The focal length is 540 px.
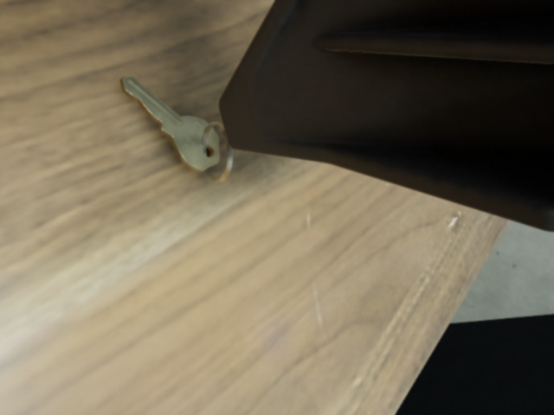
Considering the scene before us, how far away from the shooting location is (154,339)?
15.0 cm

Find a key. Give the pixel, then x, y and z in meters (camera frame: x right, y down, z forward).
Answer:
[193,143], at (-0.027, -0.021, 0.173)

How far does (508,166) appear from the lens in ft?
0.275

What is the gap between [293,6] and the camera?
3.73 inches

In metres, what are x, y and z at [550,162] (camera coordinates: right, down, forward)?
(0.042, -0.007, 0.082)

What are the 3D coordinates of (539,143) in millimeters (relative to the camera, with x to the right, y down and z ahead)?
(41, -10, 84)

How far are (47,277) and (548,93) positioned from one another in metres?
0.116

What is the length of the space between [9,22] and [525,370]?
43.9 cm

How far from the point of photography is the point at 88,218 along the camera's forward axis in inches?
5.69

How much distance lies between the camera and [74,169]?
0.476 ft

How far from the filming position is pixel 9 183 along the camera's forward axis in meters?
0.132

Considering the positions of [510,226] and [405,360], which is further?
[510,226]

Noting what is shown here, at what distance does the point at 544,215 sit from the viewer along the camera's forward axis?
0.236 ft

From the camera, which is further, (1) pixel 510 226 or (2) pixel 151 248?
(1) pixel 510 226

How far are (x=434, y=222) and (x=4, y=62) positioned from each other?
21.0 cm

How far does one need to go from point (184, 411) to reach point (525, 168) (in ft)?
0.372

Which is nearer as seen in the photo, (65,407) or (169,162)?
(65,407)

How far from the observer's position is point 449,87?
0.289 feet
